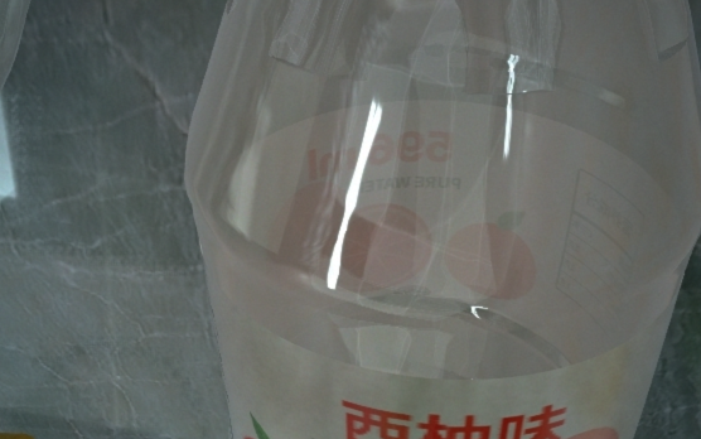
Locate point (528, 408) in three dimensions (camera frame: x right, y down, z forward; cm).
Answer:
(1.9, 2.0, 7.5)

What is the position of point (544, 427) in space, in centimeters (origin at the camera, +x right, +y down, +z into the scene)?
(2.2, 2.3, 7.7)

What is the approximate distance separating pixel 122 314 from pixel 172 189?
0.040 metres

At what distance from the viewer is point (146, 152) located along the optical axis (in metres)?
0.135

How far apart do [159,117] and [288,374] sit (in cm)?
7.0

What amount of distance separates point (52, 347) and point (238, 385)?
0.322ft

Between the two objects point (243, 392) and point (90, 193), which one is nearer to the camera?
point (243, 392)

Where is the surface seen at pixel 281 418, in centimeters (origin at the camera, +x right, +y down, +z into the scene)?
(-0.9, 2.5, 8.6)

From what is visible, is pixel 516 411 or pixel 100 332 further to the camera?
pixel 100 332

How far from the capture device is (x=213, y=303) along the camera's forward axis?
0.294ft

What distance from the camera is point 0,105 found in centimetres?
13.2

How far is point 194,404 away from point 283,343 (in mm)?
113

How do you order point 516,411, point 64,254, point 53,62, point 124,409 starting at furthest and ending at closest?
point 124,409 > point 64,254 > point 53,62 > point 516,411

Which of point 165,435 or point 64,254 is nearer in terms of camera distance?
point 64,254

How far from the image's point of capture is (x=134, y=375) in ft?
0.571

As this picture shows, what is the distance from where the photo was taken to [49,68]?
4.98 inches

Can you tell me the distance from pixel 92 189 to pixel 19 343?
0.055m

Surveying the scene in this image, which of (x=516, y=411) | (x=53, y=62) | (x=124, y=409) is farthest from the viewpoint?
(x=124, y=409)

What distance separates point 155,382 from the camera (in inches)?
6.89

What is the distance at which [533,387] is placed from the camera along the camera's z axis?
0.073 metres

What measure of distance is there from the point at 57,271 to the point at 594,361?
12.3cm

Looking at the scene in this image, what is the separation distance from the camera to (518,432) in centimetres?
7.7

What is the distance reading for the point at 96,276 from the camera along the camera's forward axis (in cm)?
15.5
